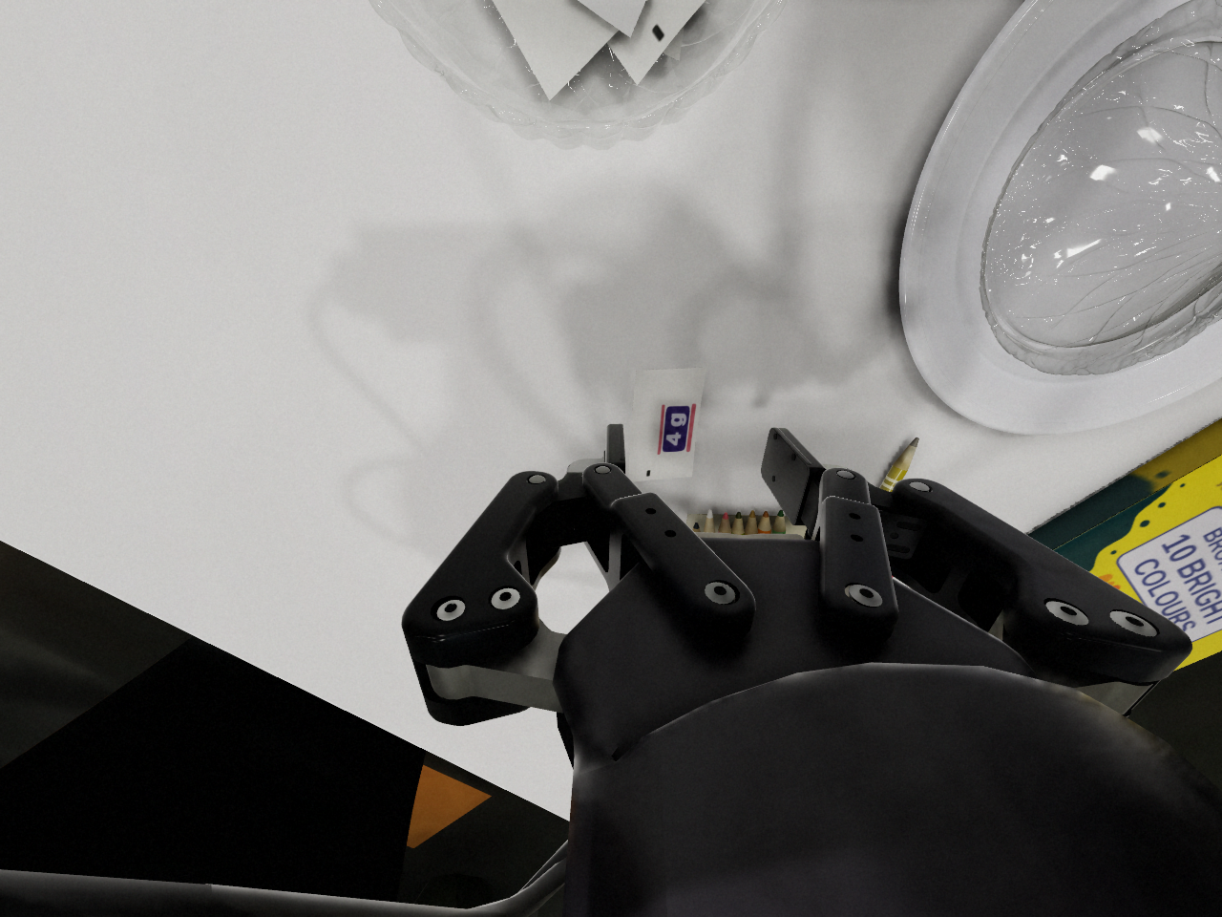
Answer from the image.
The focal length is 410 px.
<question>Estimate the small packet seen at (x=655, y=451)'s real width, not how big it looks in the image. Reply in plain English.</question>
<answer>Something like 3.3 centimetres.</answer>
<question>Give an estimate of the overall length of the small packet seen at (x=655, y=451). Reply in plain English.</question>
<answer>I'd guess 5.9 centimetres.</answer>
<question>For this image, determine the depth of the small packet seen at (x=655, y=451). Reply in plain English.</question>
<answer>About 21.2 centimetres from the camera.</answer>
